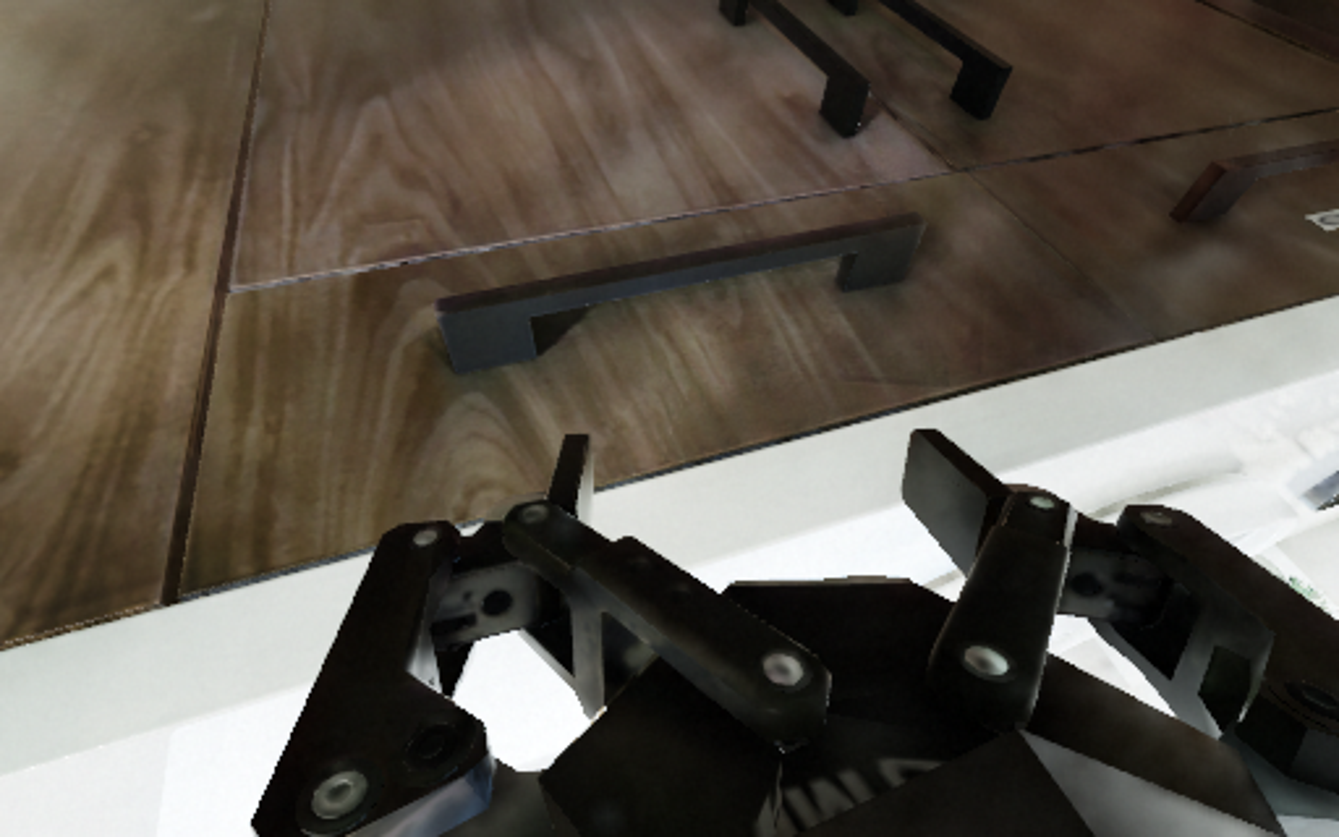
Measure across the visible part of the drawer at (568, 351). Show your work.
Actual span ≈ 40.4 cm
Opposite edges: (201, 449), (1029, 229)
Apparent span = √((1029 − 201)² + (449 − 229)²) = 857 px
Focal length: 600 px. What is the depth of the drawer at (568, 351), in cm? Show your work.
Distance from the camera = focal length × actual span / apparent span = 600 × 40.4 / 857 = 28.3 cm
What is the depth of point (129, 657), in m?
0.18
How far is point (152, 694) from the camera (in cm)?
17.1
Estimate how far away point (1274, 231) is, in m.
0.34
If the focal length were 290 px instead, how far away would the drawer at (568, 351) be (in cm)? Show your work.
Distance from the camera = focal length × actual span / apparent span = 290 × 40.4 / 857 = 13.7 cm
